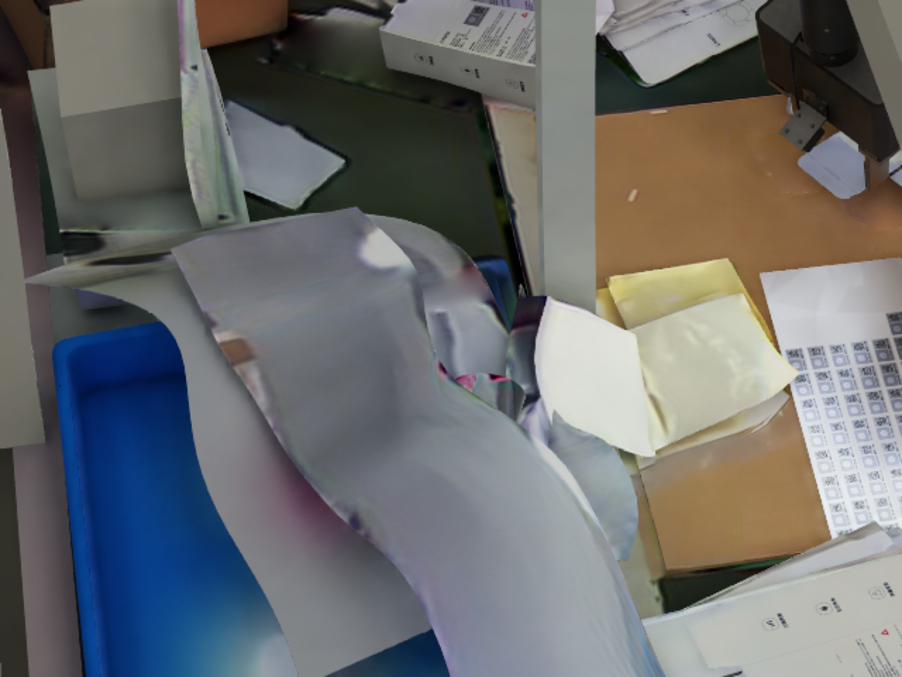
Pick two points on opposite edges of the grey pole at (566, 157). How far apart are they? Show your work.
Actual size: about 4.5 cm
Endpoints: (537, 157), (594, 157)
Apparent size = 594 - 537 = 57 px
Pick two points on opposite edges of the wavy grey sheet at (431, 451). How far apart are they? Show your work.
Actual size: about 14.0 cm
Endpoints: (341, 518), (493, 407)
Apparent size = sqrt((493 - 341)^2 + (518 - 407)^2) = 188 px
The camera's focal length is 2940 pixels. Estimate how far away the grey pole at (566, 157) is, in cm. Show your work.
Distance from the camera = focal length * actual size / apparent size = 2940 * 4.5 / 57 = 232.1 cm
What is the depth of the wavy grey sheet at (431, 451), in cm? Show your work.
Distance from the camera = focal length * actual size / apparent size = 2940 * 14.0 / 188 = 218.9 cm
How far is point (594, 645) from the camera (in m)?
2.100
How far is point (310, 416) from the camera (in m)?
2.240
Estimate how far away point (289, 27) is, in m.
2.713
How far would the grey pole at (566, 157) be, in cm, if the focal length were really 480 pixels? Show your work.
Distance from the camera = focal length * actual size / apparent size = 480 * 4.5 / 57 = 37.9 cm
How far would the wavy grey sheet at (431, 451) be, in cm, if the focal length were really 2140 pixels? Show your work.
Distance from the camera = focal length * actual size / apparent size = 2140 * 14.0 / 188 = 159.4 cm
